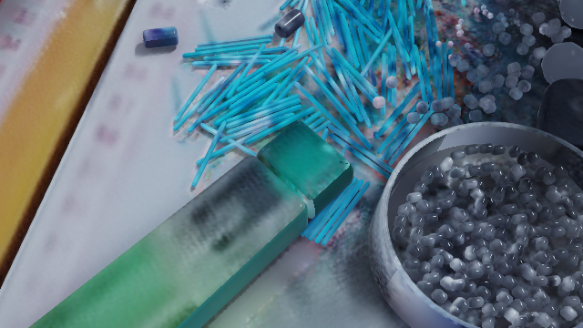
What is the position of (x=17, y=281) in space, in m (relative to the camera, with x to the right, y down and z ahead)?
(-0.057, 0.024, 0.194)

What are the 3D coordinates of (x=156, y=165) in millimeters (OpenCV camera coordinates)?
(-31, 0, 211)

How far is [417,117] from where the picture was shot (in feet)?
0.70

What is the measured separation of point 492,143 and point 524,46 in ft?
0.09

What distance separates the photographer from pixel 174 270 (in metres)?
0.18

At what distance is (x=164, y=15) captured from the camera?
0.778 ft

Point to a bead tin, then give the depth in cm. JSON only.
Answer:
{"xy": [396, 283], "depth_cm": 18.5}

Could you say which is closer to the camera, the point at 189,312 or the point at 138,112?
the point at 189,312

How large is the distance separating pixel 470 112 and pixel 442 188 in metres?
0.03

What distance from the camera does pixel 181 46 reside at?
0.759 feet

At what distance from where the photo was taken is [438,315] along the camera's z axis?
178 mm

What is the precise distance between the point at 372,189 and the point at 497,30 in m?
0.05

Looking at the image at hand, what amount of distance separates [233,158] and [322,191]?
26 millimetres

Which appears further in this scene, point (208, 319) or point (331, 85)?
point (331, 85)

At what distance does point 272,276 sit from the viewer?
19.6 cm

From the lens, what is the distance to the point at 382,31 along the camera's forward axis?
0.767ft

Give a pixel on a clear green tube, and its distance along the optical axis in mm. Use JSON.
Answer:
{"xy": [230, 246], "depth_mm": 188}

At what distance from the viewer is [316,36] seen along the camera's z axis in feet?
0.77
